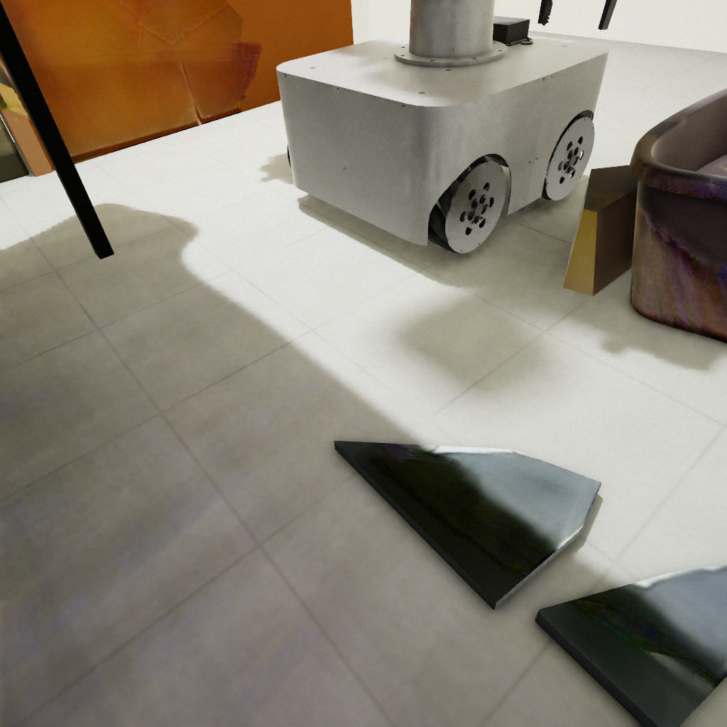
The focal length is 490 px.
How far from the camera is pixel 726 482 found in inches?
25.25

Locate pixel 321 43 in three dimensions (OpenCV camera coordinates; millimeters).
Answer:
(-177, -1361, 2094)

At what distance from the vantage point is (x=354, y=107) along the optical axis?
953mm

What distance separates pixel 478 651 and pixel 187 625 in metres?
0.318

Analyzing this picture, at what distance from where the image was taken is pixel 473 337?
34.72 inches

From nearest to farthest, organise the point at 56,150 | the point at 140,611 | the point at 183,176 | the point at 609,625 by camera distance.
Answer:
the point at 609,625 < the point at 140,611 < the point at 56,150 < the point at 183,176

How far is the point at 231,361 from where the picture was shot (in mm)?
870

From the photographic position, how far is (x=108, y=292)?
3.472 ft

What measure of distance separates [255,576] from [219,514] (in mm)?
105

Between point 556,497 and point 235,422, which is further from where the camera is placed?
point 235,422

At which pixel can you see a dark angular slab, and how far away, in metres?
[545, 506], 0.607 metres

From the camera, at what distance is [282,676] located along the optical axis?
1.662 ft

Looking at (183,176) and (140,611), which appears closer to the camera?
(140,611)

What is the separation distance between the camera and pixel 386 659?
1.682 feet

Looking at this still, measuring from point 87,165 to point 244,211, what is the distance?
0.730 m

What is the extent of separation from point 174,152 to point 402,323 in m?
1.221

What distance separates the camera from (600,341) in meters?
0.856

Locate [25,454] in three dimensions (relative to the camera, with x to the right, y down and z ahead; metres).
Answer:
(-0.508, 0.137, 0.741)
